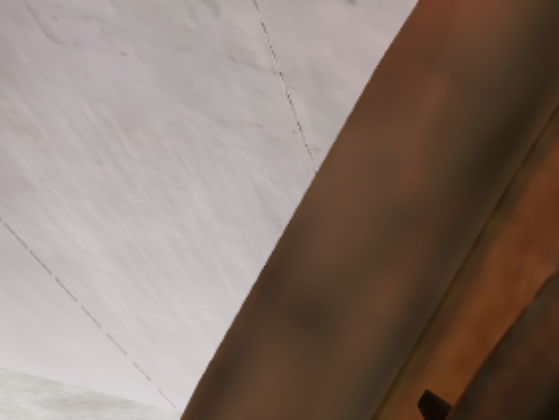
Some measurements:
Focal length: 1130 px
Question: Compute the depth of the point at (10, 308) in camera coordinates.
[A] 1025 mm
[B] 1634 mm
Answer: [B] 1634 mm

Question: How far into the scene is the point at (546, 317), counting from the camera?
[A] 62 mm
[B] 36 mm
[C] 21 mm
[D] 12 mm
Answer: [A] 62 mm

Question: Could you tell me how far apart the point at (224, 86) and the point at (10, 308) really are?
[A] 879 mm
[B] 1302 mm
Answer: [A] 879 mm

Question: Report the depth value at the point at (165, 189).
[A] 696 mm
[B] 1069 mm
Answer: [B] 1069 mm

